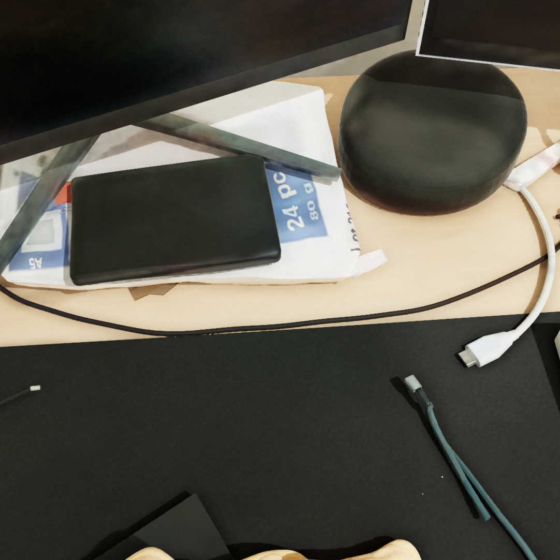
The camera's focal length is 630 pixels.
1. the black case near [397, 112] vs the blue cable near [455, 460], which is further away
The black case.
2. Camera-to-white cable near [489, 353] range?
489 millimeters.
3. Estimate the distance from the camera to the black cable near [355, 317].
518 millimeters.
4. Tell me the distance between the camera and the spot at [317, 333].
511 millimeters.
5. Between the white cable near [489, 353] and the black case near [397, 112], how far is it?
246 millimeters.
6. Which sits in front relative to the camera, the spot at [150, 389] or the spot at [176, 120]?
The spot at [150, 389].
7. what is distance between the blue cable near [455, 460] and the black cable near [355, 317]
138 millimeters.
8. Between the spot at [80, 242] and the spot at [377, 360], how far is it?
253 millimeters.
